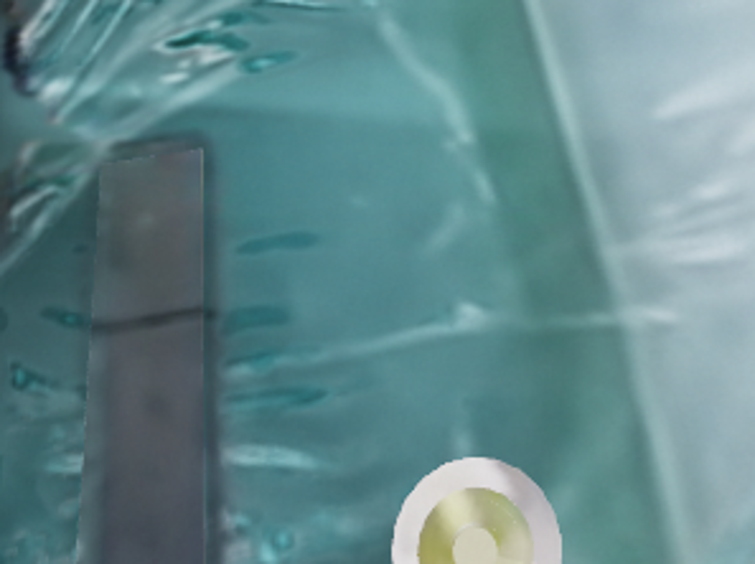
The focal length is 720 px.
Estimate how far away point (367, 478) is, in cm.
22.4
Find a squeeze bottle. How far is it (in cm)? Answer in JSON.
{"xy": [494, 560], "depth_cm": 11.1}
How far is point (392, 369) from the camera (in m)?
0.24
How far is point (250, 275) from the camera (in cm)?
25.2
